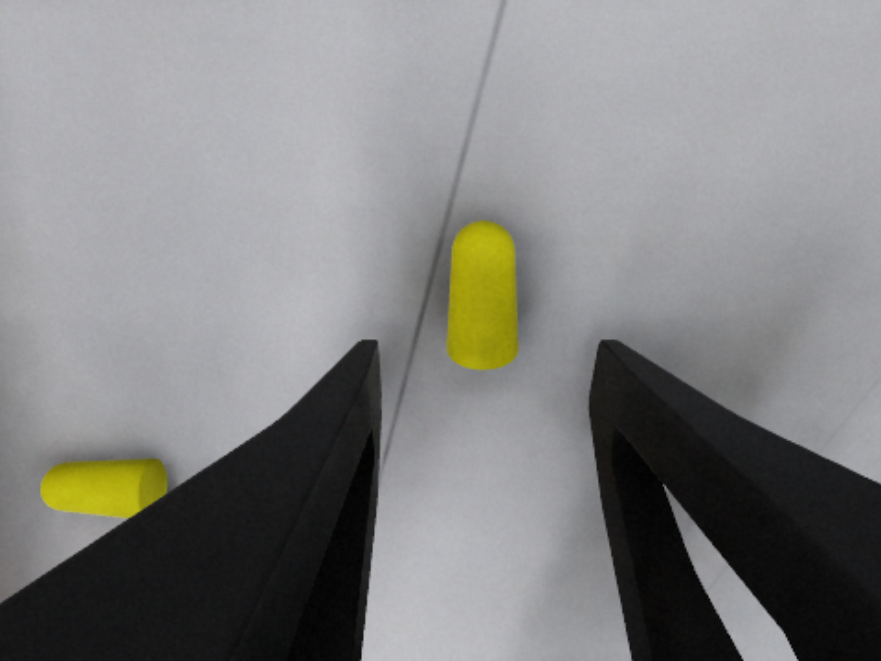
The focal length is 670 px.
gripper advance to level with pixel (103,250) - 1.8 cm
fingertip plane to pixel (685,0) - 1.7 cm
side shift to align with pixel (103,250) - left 6.6 cm
left/right shift for pixel (685,0) - right 2.6 cm
